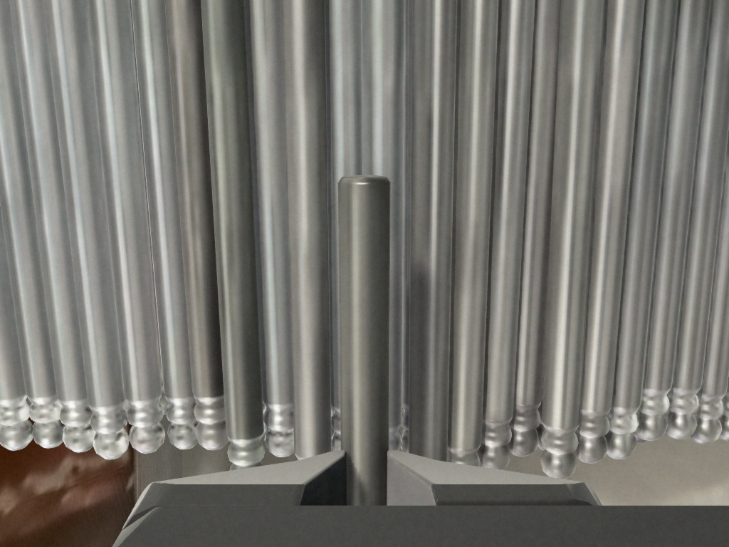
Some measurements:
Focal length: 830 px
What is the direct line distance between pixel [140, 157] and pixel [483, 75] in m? About 0.085 m, straight-line.
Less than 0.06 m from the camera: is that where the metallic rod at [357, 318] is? no
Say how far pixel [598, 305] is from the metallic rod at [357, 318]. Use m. I'd say 0.076 m.
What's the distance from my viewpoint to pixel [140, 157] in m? Looks like 0.204 m.
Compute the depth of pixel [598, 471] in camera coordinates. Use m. About 0.305 m.
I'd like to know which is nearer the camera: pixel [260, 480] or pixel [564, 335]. That's pixel [260, 480].
